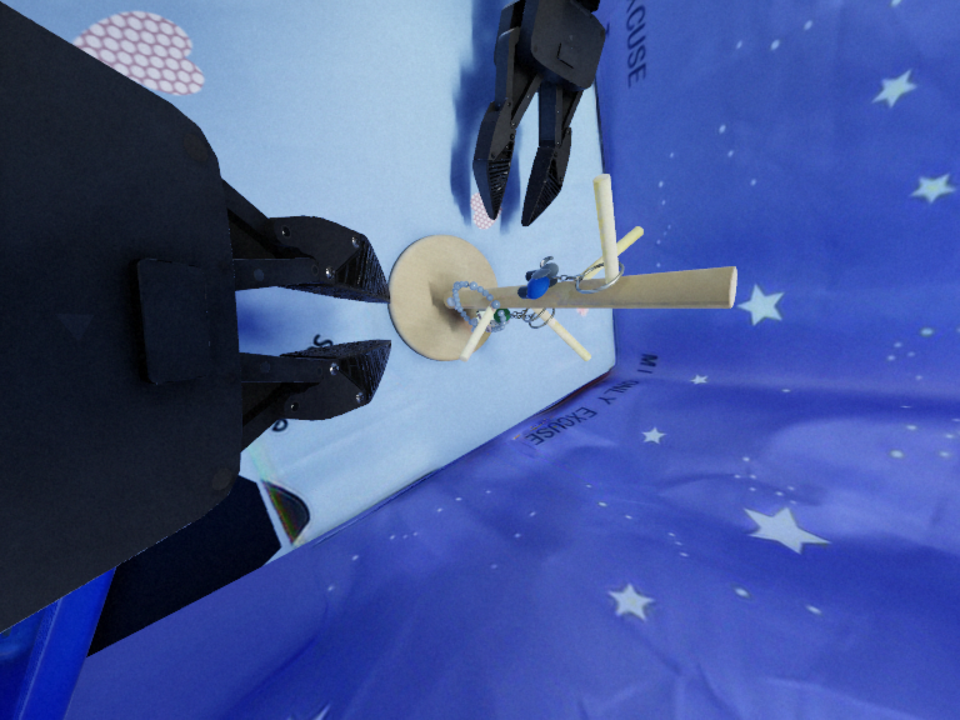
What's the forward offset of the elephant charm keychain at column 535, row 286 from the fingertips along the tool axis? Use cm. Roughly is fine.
Something like 5 cm.

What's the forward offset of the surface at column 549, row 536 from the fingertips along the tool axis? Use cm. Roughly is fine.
Something like 5 cm.

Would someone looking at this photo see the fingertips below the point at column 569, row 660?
Nope.

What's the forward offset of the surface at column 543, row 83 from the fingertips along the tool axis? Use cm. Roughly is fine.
Something like 16 cm.

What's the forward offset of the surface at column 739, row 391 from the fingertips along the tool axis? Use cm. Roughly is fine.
Something like 25 cm.

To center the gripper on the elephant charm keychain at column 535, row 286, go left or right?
Right, no doubt.

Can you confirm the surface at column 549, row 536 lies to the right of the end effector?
yep

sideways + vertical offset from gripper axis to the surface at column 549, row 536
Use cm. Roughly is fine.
You'd move 10 cm to the right and 16 cm down.

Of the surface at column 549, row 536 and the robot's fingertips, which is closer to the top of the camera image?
The robot's fingertips are closer to the top edge than the surface at column 549, row 536.

